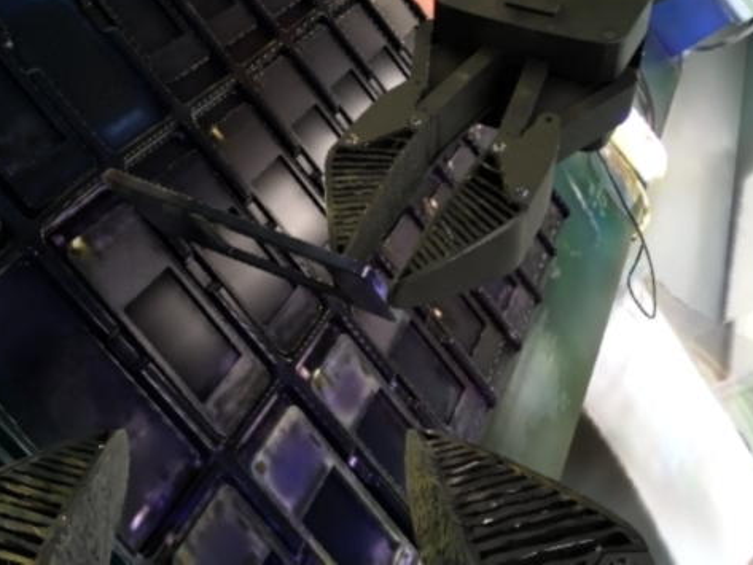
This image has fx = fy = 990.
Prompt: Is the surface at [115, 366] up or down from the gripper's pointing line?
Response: Down

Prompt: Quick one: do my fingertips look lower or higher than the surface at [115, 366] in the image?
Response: Lower

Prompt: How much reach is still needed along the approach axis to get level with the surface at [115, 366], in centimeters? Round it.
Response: About 20 centimeters

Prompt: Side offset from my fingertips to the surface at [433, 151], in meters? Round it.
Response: 0.06 meters to the right

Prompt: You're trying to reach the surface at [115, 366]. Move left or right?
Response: Left

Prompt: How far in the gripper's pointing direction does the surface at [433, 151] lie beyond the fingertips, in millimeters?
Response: About 212 millimeters

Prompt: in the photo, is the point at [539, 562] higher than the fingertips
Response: No

